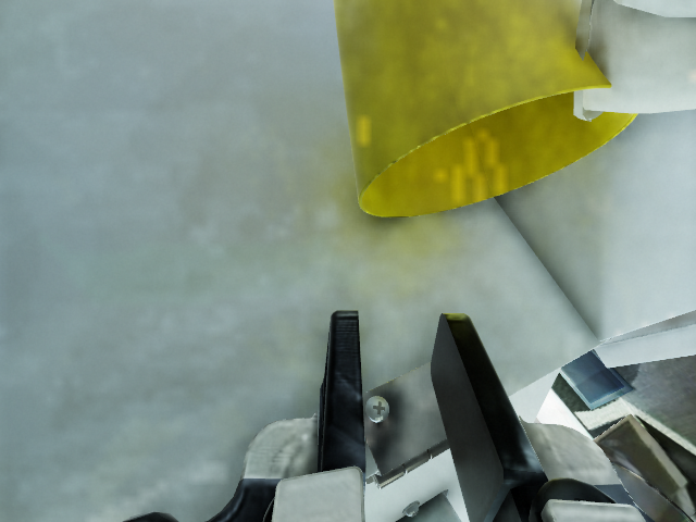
Query: Distance from camera: which is greater, the spot at (x=91, y=349) or the spot at (x=407, y=280)?
(a) the spot at (x=91, y=349)
(b) the spot at (x=407, y=280)
Result: b
Query: Distance from camera: which is greater, the spot at (x=115, y=286) or the spot at (x=383, y=7)?
(a) the spot at (x=115, y=286)
(b) the spot at (x=383, y=7)
Result: a
Query: Tell me the distance between the spot at (x=91, y=349) and the spot at (x=404, y=435).
(a) 0.149 metres
(b) 0.091 metres
Result: b
Query: depth of the spot at (x=668, y=325)
(a) 0.117 metres
(b) 0.182 metres
Result: a
Query: The spot at (x=613, y=246) is how far from the spot at (x=383, y=7)?
(a) 0.193 metres
(b) 0.101 metres
(c) 0.053 metres
Result: b
Query: Range to the spot at (x=404, y=435)?
(a) 0.099 metres
(b) 0.056 metres
(c) 0.018 metres
(d) 0.031 metres
Result: a
Query: What distance is there between the spot at (x=668, y=325) and the spot at (x=407, y=280)?
(a) 0.046 metres
(b) 0.088 metres
Result: b
Query: Camera-to-spot at (x=613, y=246) range?
(a) 0.054 metres
(b) 0.113 metres
Result: b
